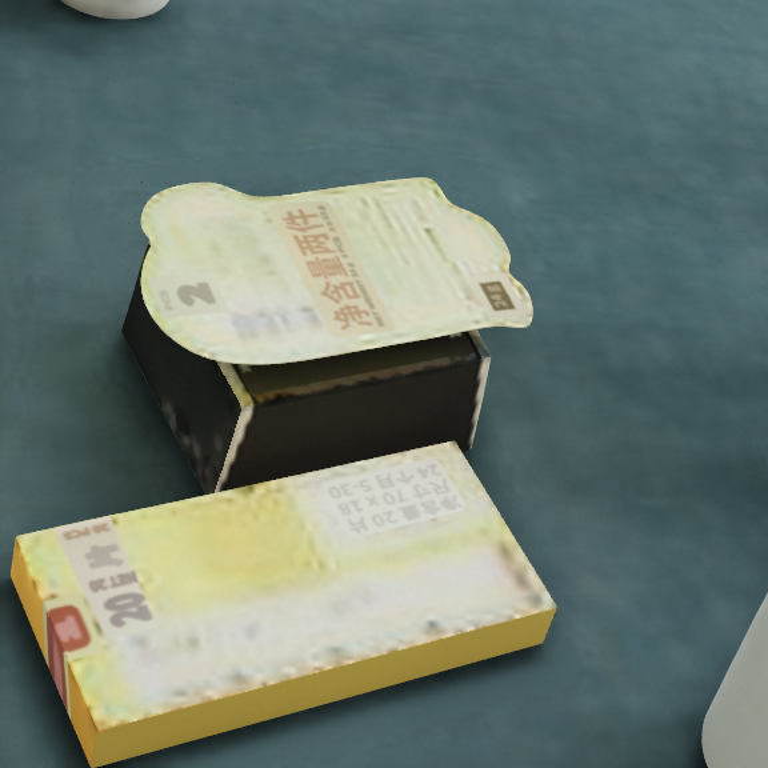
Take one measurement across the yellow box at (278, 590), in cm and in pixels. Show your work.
True size ≈ 15.3 cm
Opposite edges: (44, 655), (507, 527)
Size in the image = √((507 - 44)² + (655 - 527)²) = 480 px
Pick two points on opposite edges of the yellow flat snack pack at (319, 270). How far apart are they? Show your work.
True size ≈ 12.3 cm
Opposite edges: (141, 275), (509, 266)
Size in the image = √((509 - 141)² + (275 - 266)²) = 368 px
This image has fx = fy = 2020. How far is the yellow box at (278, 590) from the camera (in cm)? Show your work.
Depth = focal length × true size / size in the image = 2020 × 15.3 / 480 = 64.4 cm
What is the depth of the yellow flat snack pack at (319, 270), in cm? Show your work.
Depth = focal length × true size / size in the image = 2020 × 12.3 / 368 = 67.5 cm
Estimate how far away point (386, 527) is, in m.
0.64
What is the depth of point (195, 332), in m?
0.62
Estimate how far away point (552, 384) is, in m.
0.73
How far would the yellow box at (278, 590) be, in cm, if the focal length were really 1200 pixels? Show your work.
Depth = focal length × true size / size in the image = 1200 × 15.3 / 480 = 38.2 cm
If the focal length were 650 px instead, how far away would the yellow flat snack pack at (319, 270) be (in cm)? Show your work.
Depth = focal length × true size / size in the image = 650 × 12.3 / 368 = 21.7 cm
